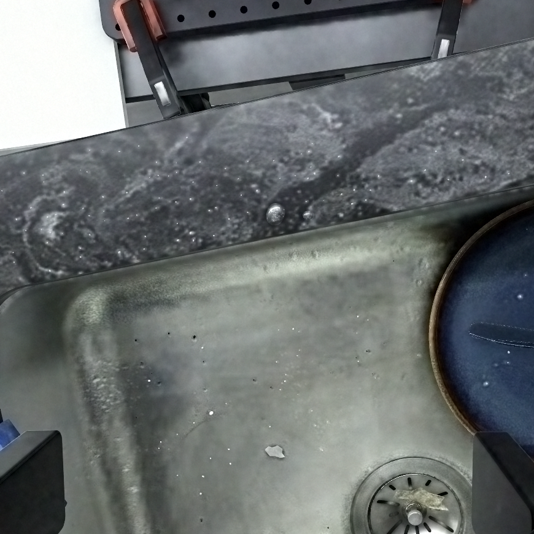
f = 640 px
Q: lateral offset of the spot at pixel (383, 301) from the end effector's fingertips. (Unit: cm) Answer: right: 6.9 centimeters
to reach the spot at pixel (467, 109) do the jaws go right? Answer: yes
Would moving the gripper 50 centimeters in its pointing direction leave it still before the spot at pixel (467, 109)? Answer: no
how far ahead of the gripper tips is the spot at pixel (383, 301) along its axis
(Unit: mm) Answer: 398 millimeters
